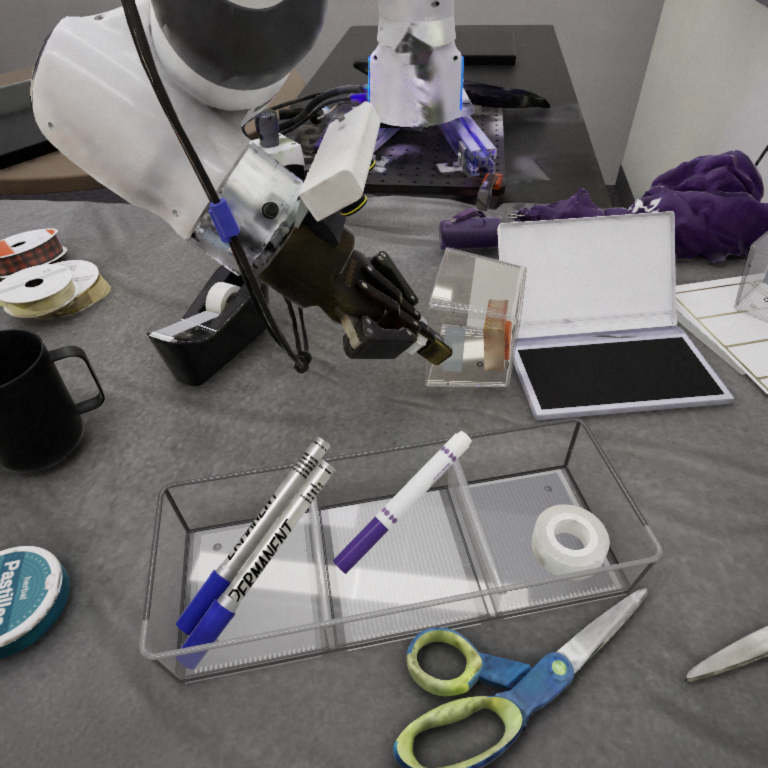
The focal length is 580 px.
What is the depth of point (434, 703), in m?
0.367
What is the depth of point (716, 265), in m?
0.727
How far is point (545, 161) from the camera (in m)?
0.972
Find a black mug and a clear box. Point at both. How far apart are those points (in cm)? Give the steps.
Black mug: at (28, 422), depth ≈ 47.2 cm
Clear box: at (472, 295), depth ≈ 49.4 cm
Gap across the image ≈ 38.2 cm
Depth gap = 49.4 - 47.2 = 2.2 cm
Straight-line distance = √(gap across the image² + depth gap²) = √(38.2² + 2.2²) = 38.3 cm
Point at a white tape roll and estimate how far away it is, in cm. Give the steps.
Position in the image: (553, 558)
Edges: (532, 545), (606, 530)
Span in pixels = √((606 - 532)² + (545 - 530)²) = 76 px
Physical span ≈ 5.6 cm
Depth = focal length · physical span / span in pixels = 580 · 5.6 / 76 = 42.7 cm
